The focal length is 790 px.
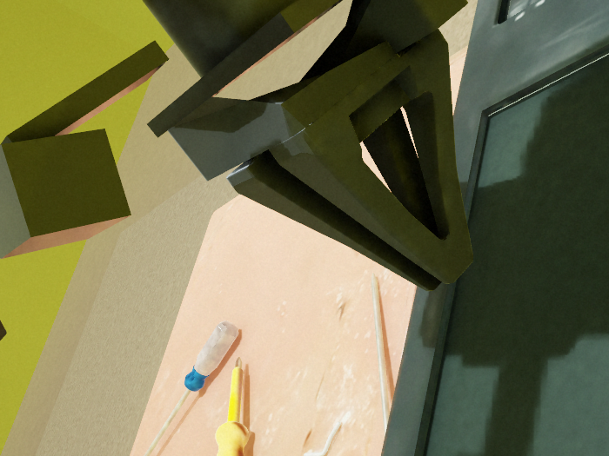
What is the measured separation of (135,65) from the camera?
22.2cm

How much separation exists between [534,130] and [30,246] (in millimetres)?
195

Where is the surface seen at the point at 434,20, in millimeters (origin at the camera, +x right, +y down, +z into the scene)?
(37, -59, 227)

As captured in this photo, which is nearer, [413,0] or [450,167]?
[413,0]

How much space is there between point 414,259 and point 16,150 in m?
0.13

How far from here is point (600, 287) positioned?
0.802 ft

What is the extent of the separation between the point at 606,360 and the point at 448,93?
9.9 centimetres

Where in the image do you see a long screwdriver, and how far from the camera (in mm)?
(382, 379), 400 mm

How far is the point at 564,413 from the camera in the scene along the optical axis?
0.767 feet

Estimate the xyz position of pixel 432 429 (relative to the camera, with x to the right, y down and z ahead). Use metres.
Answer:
(0.047, 0.074, 0.284)

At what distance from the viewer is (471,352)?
0.934 ft

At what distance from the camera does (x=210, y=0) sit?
22.9 cm

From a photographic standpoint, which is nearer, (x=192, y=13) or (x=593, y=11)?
(x=192, y=13)

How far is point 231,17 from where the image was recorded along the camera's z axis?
22.9 centimetres

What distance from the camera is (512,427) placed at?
25.0 cm

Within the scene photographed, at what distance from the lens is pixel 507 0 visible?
0.38 meters

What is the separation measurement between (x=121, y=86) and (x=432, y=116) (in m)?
0.10
